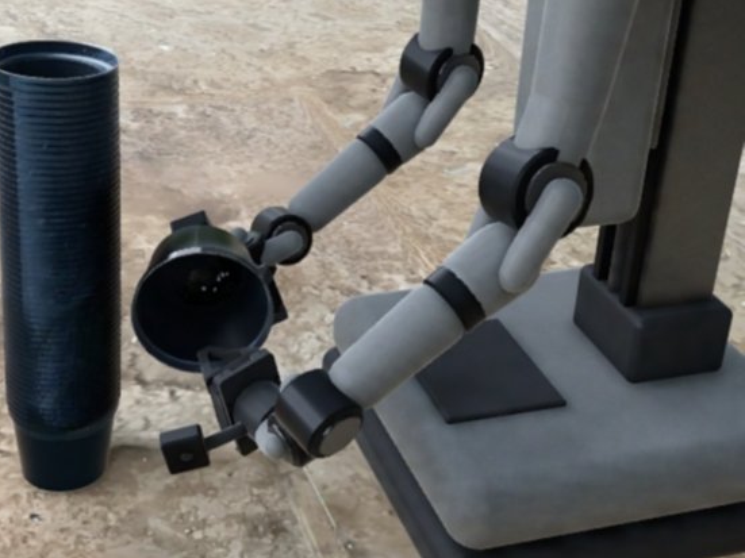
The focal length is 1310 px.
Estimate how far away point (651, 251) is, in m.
1.503
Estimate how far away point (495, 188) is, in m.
1.174
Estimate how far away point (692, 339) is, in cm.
155.0
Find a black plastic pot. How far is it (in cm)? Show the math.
Pixel: (192, 287)
Edges: (132, 325), (259, 272)
Size in the image = √((259 − 132)² + (325 − 272)²) = 138 px
Physical size ≈ 14.6 cm
Depth = focal length × physical size ÷ size in the image = 1310 × 14.6 ÷ 138 = 138.6 cm
